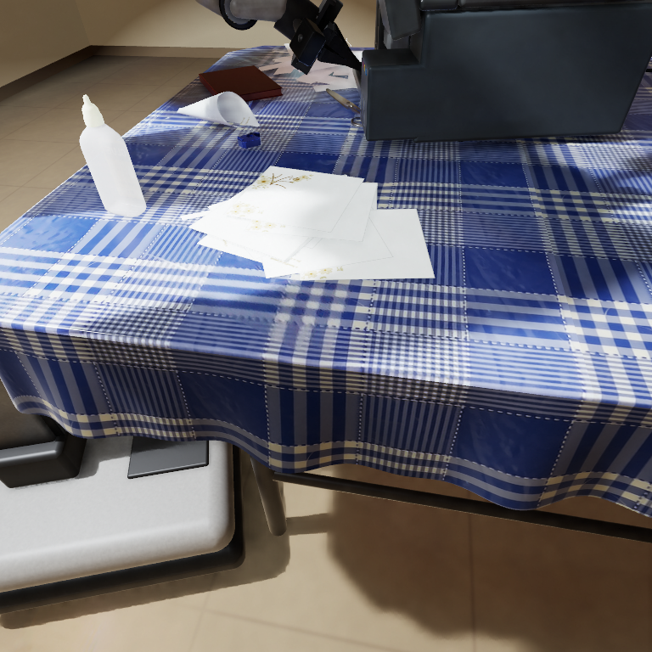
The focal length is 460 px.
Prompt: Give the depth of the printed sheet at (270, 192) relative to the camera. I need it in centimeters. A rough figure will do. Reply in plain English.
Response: That's 51 cm.

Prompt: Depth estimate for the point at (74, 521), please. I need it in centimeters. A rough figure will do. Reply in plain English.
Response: About 80 cm.

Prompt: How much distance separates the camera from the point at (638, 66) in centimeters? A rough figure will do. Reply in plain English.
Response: Depth: 54 cm.

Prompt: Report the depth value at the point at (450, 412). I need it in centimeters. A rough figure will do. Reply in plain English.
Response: That's 34 cm.

